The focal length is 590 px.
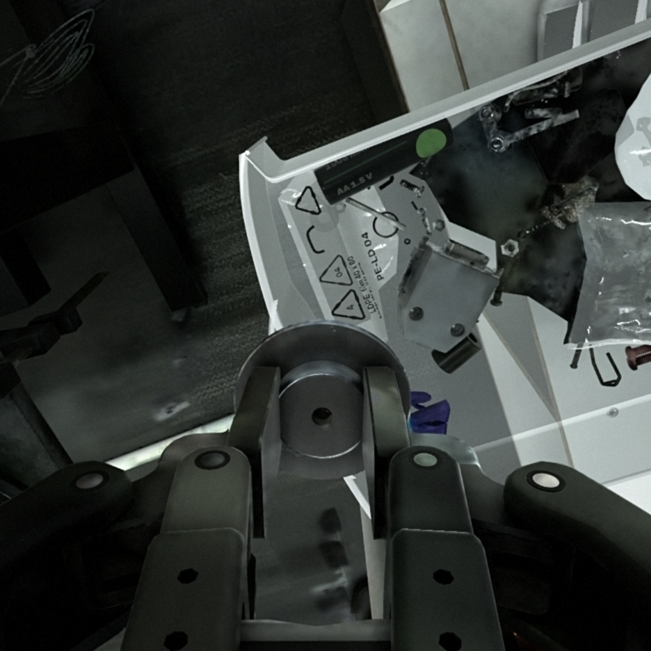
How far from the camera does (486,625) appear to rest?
0.06 m

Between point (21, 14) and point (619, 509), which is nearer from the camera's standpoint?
point (619, 509)

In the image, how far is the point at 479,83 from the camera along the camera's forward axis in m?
0.31

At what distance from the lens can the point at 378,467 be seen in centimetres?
10.9

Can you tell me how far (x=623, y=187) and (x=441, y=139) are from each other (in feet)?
0.24

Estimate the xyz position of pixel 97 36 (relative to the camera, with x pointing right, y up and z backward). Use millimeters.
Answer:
(-392, 497, -1015)

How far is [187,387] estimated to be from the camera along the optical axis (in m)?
1.28

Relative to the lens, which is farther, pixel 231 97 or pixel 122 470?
pixel 231 97

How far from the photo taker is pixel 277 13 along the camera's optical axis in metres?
1.00

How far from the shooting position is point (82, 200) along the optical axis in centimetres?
112.3

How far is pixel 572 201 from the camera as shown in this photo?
214 millimetres

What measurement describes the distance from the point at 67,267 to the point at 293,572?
897 millimetres

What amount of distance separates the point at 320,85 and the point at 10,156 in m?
0.56

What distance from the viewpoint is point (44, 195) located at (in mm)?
723

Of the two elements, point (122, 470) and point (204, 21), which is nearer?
point (122, 470)

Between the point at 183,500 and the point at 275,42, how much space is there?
1064mm

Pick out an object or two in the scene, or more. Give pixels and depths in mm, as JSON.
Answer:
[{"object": "metallic linkage", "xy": [492, 115], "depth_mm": 200}, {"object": "grey angular block", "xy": [446, 312], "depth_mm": 221}]

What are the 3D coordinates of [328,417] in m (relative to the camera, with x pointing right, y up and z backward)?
(0.001, -0.022, -0.144)
